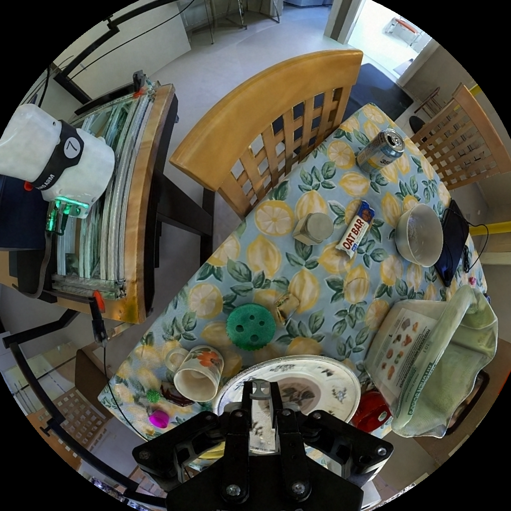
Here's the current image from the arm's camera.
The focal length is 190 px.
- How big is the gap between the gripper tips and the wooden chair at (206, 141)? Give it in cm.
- roughly 25.7 cm
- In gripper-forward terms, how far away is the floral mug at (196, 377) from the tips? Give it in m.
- roughly 0.225 m
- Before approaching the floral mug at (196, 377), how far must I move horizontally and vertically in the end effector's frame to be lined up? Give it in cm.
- left: 13.4 cm, down: 14.5 cm
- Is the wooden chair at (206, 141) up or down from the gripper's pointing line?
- up
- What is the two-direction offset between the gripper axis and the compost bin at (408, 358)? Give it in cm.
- right: 27.6 cm, down: 7.1 cm
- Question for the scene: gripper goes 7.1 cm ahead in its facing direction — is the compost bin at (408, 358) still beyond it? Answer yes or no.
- yes
